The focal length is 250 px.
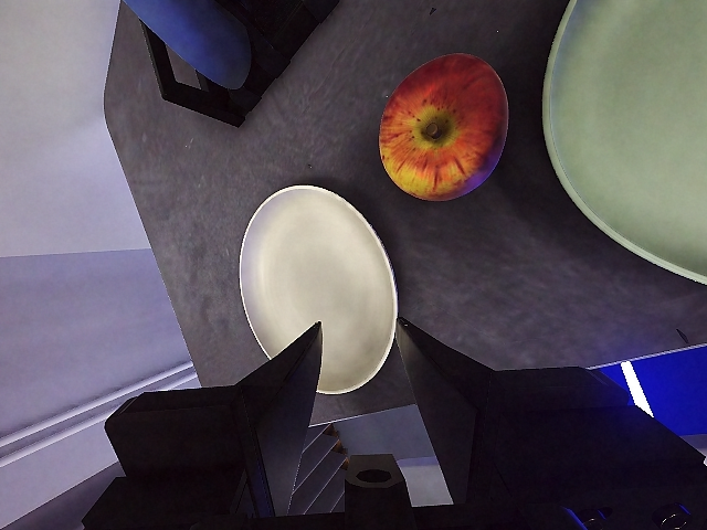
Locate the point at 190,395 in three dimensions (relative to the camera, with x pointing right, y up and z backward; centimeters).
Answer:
(-3.4, -2.8, -5.3)

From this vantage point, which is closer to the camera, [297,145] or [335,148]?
[335,148]

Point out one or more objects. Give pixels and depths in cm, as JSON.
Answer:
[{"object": "red apple", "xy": [436, 133], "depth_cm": 12.2}]

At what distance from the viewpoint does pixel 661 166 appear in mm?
121

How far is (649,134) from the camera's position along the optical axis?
122 millimetres

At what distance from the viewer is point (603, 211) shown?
4.99 inches

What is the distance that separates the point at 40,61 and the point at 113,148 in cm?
21.9

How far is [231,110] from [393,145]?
0.789ft

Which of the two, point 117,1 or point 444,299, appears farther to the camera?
point 117,1

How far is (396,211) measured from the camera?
204 mm

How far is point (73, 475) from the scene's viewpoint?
703mm

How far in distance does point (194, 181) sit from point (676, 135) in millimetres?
472

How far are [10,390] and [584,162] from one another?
1.286m

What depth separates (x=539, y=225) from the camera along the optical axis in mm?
153

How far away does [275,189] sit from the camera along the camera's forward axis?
28.0 centimetres

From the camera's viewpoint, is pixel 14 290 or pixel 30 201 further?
pixel 14 290

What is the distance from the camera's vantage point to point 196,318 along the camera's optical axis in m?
0.431

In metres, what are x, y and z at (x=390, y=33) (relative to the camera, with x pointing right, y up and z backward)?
(0.028, 0.175, -0.189)
